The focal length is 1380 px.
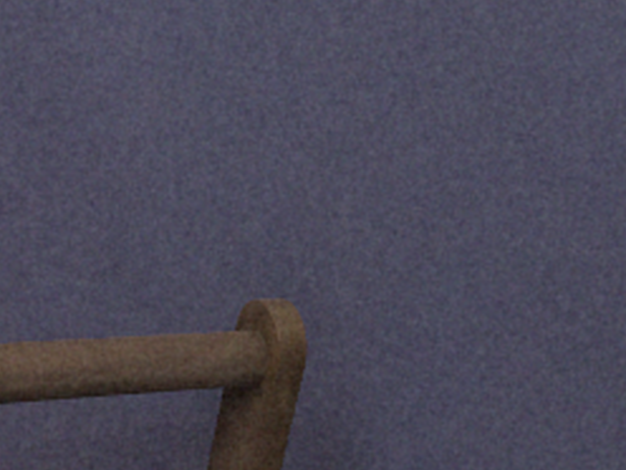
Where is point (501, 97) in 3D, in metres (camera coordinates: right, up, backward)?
(0.092, 0.067, -0.687)

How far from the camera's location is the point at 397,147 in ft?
2.36

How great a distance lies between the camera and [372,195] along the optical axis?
732mm

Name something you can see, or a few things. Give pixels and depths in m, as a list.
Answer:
- wooden garment rack [248, 403]: 0.678 m

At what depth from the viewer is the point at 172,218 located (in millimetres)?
793

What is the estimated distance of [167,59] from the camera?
30.27 inches

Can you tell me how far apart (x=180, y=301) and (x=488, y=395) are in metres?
0.19

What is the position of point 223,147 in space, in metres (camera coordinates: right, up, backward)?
(-0.050, 0.048, -0.766)

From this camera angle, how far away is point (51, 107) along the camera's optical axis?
0.81m

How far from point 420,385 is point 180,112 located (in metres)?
0.20

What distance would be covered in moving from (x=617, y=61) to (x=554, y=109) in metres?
0.04

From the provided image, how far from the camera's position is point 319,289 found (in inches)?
29.92

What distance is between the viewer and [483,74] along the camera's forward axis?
27.11 inches

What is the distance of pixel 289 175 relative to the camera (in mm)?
752
